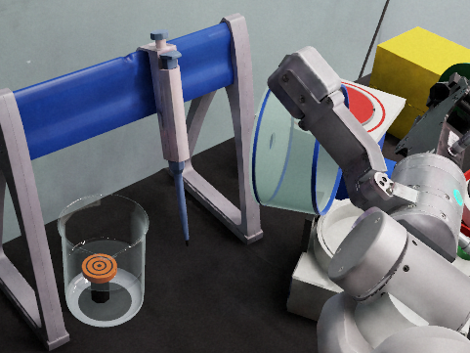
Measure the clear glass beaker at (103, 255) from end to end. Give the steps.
Real size ≈ 14.2 cm
Edge pixels: (103, 193), (103, 326)
Size in pixels = 326 - 193 = 133 px
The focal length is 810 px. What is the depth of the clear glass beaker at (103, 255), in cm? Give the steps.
Distance from the camera = focal length × real size / size in pixels = 810 × 14.2 / 133 = 86.5 cm
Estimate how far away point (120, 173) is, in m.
1.522
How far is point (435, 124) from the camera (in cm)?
67.8
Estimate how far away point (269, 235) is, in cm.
101.0
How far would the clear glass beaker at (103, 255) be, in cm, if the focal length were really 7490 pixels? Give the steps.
Distance from the camera = focal length × real size / size in pixels = 7490 × 14.2 / 133 = 799.7 cm
